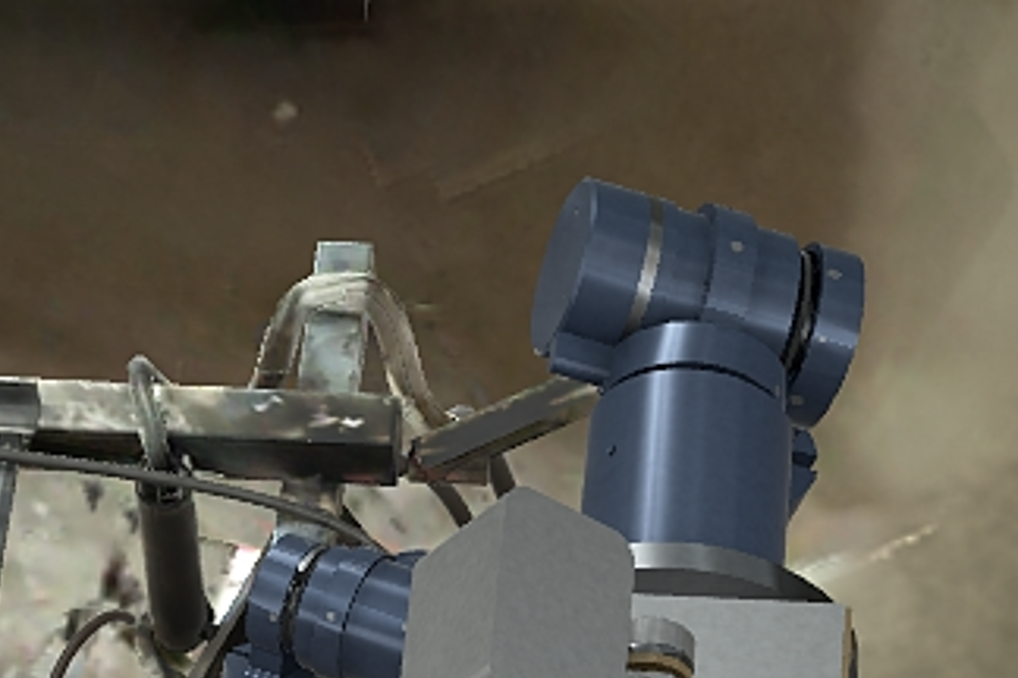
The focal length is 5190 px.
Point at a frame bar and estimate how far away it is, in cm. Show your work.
Pixel: (353, 434)
Opposite edges: (275, 479), (279, 389)
Size in pixels = √((279 − 275)² + (479 − 389)²) = 90 px
Real size ≈ 5.3 cm
Depth = focal length × real size ÷ size in pixels = 5190 × 5.3 ÷ 90 = 305.6 cm
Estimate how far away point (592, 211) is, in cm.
258.9
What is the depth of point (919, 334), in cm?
412.7
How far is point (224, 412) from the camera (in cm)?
303.2
